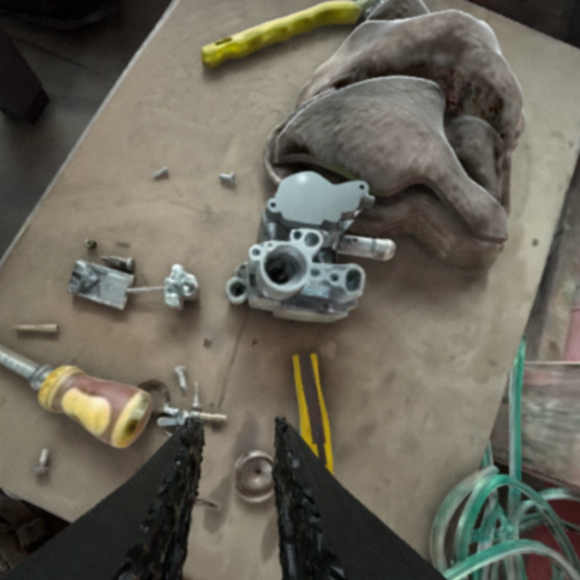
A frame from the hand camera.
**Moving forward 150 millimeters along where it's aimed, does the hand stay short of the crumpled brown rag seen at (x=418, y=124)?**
nope

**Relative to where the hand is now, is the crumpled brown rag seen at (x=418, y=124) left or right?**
Right, as far as I can tell.

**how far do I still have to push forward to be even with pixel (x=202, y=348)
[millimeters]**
95 millimeters ahead.

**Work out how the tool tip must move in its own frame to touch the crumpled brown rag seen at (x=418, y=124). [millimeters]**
Move 93 millimeters to the right, 106 millimeters up and 109 millimeters forward.

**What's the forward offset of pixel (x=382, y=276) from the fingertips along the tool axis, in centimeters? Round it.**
Approximately 13 centimeters.

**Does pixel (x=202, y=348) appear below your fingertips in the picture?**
Nope.

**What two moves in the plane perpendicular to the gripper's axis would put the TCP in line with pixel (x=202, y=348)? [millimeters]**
The alignment correction needed for pixel (x=202, y=348) in the gripper's own frame is 27 millimeters to the left and 22 millimeters down.

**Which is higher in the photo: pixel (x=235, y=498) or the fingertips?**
The fingertips are higher in the photo.

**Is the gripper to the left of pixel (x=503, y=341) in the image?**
yep

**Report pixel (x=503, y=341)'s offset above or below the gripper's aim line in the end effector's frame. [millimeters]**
For the arm to point straight at pixel (x=503, y=341), its up/down shift in the gripper's own frame is 23 millimeters down.

